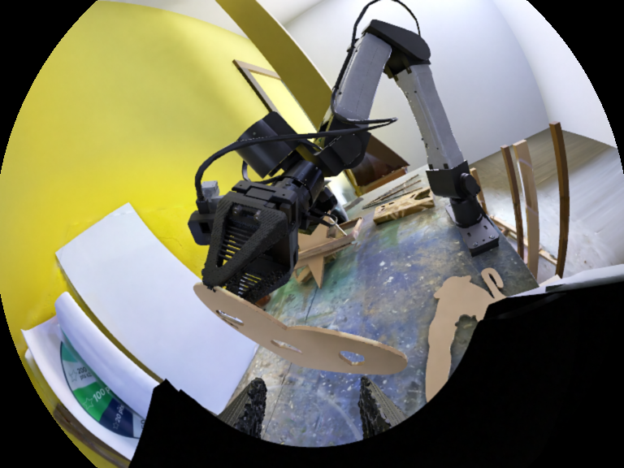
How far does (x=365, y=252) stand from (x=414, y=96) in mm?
429

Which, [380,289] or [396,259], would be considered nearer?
[380,289]

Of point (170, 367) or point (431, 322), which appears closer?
point (431, 322)

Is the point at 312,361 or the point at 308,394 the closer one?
the point at 312,361

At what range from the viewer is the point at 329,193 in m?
0.295

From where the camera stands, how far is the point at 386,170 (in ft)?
3.761

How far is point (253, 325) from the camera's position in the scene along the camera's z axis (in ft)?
0.564

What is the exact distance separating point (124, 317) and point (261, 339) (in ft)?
1.373

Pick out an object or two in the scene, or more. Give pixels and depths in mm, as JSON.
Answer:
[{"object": "tan star cutout", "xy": [318, 260], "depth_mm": 622}, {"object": "curled white sheet", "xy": [124, 387], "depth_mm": 244}, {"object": "light brown block", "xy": [407, 202], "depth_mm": 644}, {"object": "thin brown sticks", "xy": [367, 205], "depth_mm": 871}]

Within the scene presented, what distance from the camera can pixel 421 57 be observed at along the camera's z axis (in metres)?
0.249

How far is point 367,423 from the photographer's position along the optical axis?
0.070 metres

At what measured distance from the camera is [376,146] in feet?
3.617

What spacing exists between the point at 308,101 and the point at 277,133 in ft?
3.705

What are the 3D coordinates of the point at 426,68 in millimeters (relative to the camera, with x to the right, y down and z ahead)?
(200, -289, 269)

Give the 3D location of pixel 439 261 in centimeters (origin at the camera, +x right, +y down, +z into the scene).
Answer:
(26.7, 5.7, 40.4)

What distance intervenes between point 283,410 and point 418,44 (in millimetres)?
688

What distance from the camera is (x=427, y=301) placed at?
0.345 meters

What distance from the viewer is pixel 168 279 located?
0.481 meters
